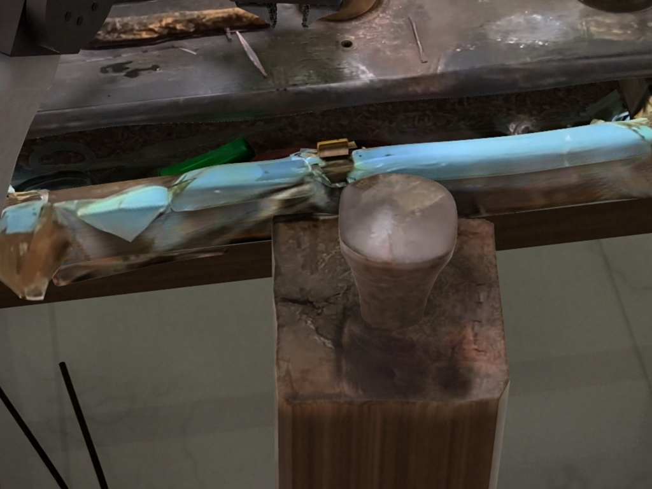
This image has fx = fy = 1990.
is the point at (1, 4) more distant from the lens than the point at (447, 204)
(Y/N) N
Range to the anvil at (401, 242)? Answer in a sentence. In this image, the depth of the anvil at (401, 242) is roughly 1.22 m.
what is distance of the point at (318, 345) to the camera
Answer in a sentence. The estimated depth of the point at (318, 345) from the camera is 1.27 m.
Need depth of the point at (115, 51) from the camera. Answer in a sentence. Along the camera's viewing axis, the point at (115, 51) is 1.37 m out.
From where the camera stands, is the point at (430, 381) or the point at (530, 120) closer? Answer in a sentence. Comparing the point at (430, 381) and the point at (530, 120), the smaller distance from the camera belongs to the point at (430, 381).
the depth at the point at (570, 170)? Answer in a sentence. The point at (570, 170) has a depth from the camera of 1.37 m.
